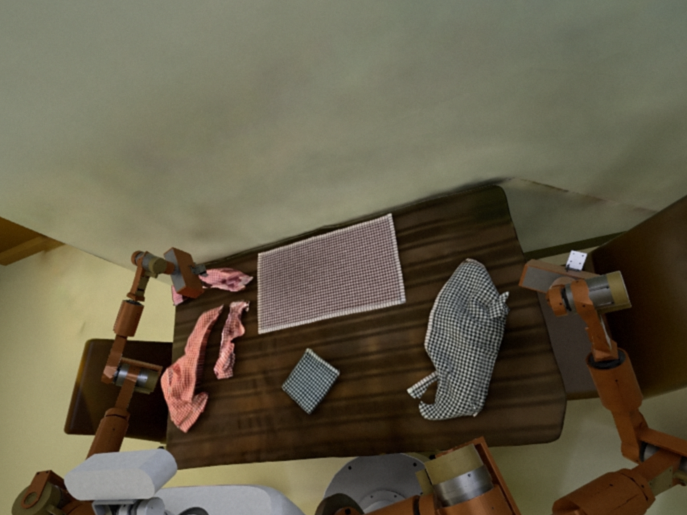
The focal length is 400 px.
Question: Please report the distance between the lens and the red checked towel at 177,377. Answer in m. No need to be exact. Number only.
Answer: 1.4

